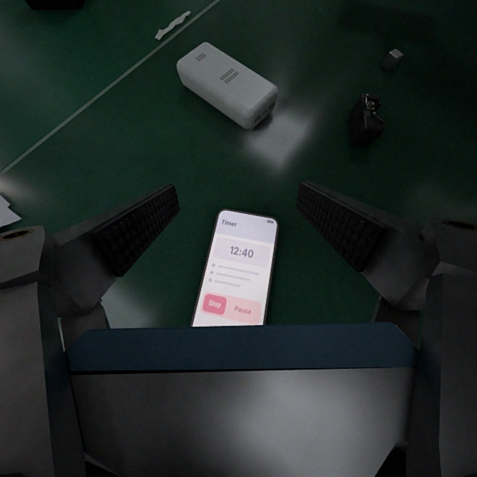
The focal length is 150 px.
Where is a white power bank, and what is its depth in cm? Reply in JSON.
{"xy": [214, 66], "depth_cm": 21.4}
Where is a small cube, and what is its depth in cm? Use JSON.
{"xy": [396, 55], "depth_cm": 23.7}
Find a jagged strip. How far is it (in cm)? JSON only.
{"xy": [159, 33], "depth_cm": 27.2}
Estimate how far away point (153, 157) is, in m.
0.217
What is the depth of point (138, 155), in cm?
21.8
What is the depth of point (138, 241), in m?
0.067
